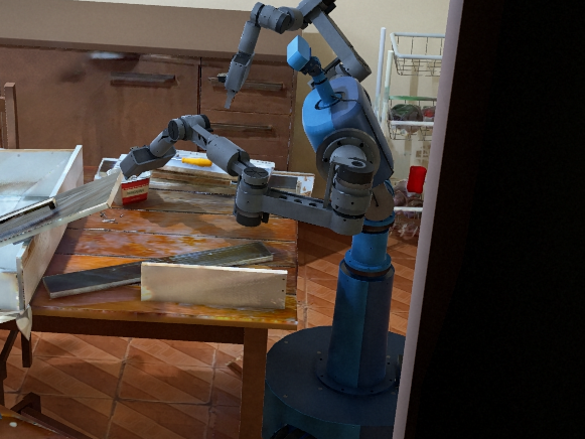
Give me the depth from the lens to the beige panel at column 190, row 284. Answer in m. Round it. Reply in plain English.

It's about 2.6m away.

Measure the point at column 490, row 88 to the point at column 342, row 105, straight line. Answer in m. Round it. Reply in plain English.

Somewhere around 1.5m.

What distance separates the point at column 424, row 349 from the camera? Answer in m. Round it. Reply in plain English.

1.5m, roughly.

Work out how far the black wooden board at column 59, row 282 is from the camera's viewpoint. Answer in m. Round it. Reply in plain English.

Close to 2.6m.

